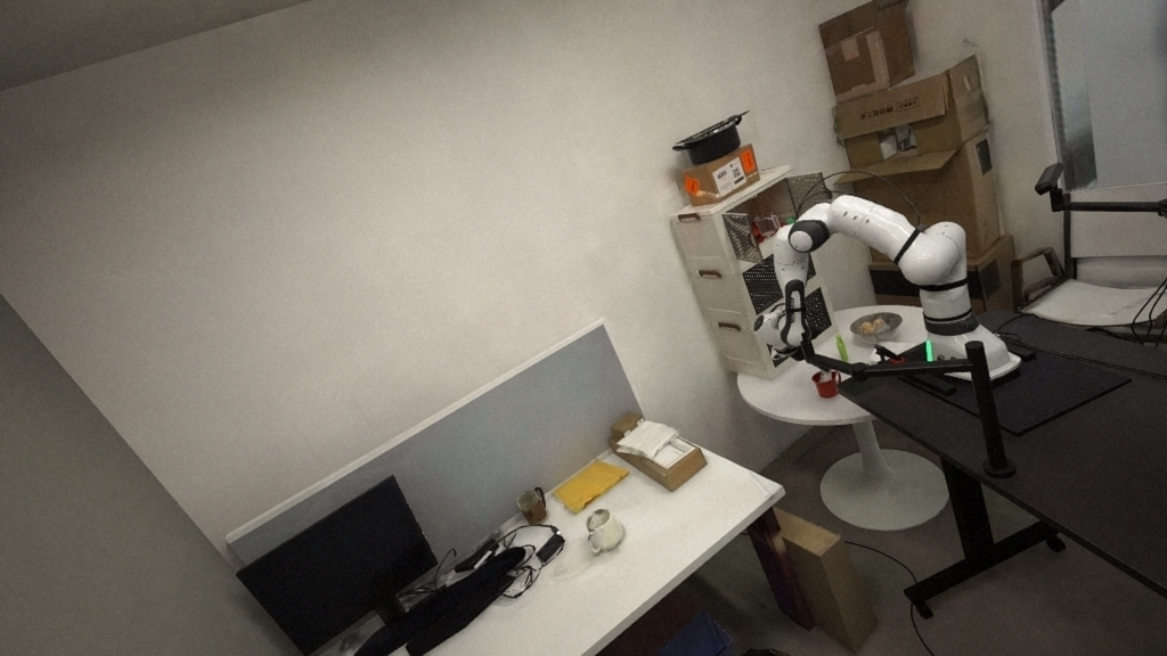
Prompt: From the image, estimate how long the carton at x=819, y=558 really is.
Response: 0.50 m

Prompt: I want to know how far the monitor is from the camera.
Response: 1.70 m

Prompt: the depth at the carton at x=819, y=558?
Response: 1.71 m

